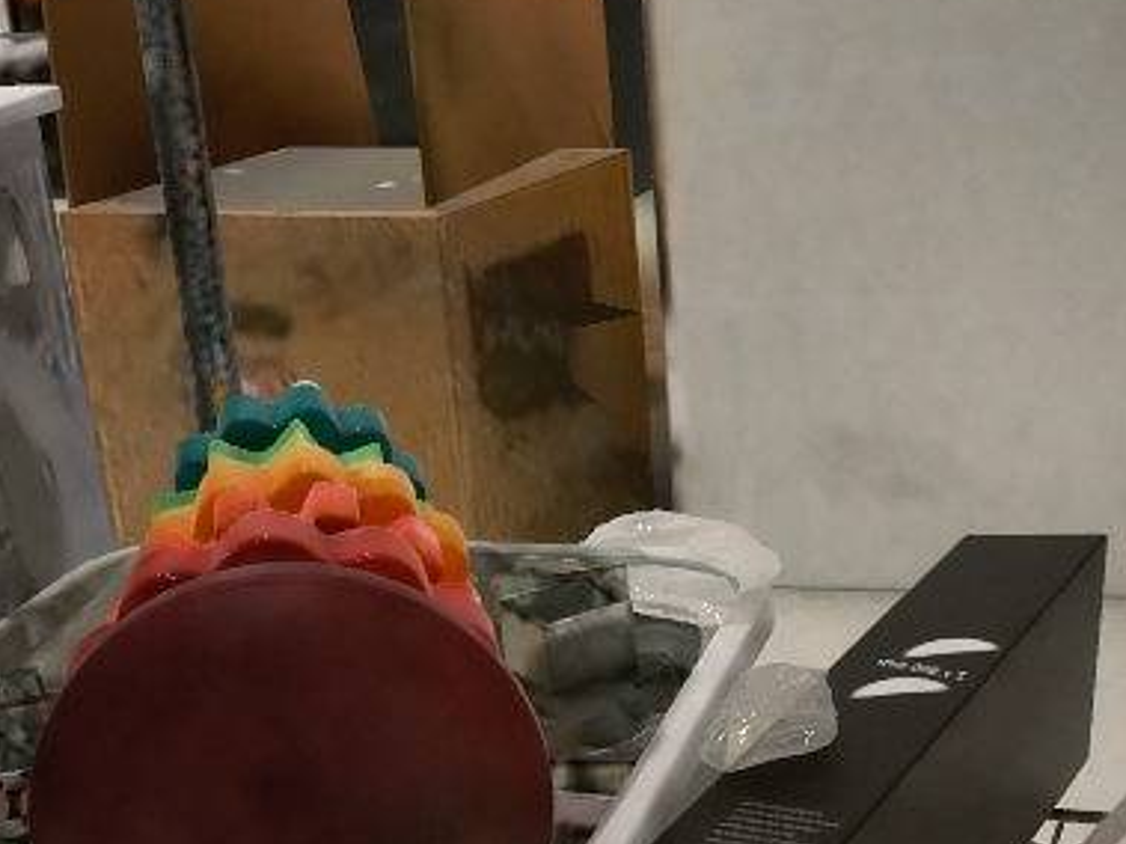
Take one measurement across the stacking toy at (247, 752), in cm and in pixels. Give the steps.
Actual size ≈ 14.8 cm
Opposite edges: (35, 744), (549, 764)
Apparent size = sqrt((549 - 35)^2 + (764 - 744)^2) = 514 px
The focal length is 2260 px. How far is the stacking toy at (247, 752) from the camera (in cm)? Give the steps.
Distance from the camera = focal length * actual size / apparent size = 2260 * 14.8 / 514 = 65.1 cm
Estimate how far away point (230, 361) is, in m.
1.026
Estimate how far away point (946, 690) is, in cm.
83.6
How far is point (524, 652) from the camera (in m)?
0.868
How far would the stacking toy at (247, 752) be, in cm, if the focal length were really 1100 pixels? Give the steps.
Distance from the camera = focal length * actual size / apparent size = 1100 * 14.8 / 514 = 31.7 cm
